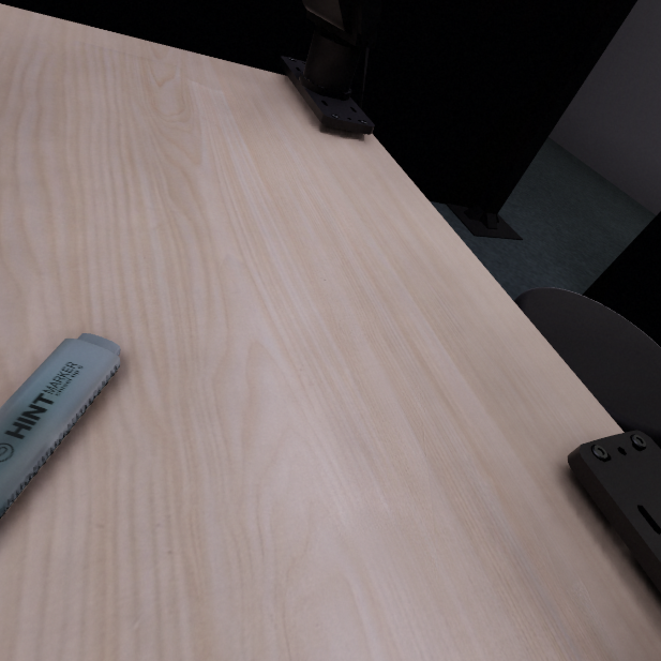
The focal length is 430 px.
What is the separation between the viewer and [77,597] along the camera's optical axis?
5.65 inches

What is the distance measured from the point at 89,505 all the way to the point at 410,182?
0.44 metres

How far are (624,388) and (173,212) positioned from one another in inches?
27.15

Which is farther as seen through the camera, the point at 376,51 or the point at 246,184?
the point at 376,51

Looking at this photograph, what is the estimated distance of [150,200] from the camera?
30.8cm

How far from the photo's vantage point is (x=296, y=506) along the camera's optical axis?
188mm

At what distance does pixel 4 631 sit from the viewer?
0.434ft

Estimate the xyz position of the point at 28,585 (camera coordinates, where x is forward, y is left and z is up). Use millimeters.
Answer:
(142, 98, -83)

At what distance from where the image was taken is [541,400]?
0.956 feet

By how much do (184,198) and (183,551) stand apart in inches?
9.74

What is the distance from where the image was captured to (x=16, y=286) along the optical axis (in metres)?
0.22

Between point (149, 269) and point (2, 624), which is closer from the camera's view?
point (2, 624)

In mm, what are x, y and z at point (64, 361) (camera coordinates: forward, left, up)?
(185, 113, -13)

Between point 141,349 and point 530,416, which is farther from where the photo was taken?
point 530,416

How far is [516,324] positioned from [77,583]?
0.32 metres

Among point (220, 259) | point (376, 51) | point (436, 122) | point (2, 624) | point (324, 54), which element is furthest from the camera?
point (436, 122)

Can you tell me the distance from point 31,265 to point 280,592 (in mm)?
207

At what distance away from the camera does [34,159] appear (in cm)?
29.9

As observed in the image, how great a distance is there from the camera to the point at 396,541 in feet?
0.63

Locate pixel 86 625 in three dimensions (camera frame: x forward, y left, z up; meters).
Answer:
(0.139, 0.078, -0.094)

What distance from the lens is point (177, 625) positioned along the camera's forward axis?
0.15 metres

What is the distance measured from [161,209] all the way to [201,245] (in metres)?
0.04

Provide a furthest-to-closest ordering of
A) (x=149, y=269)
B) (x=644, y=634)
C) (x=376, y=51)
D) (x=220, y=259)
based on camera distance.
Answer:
(x=376, y=51)
(x=220, y=259)
(x=149, y=269)
(x=644, y=634)
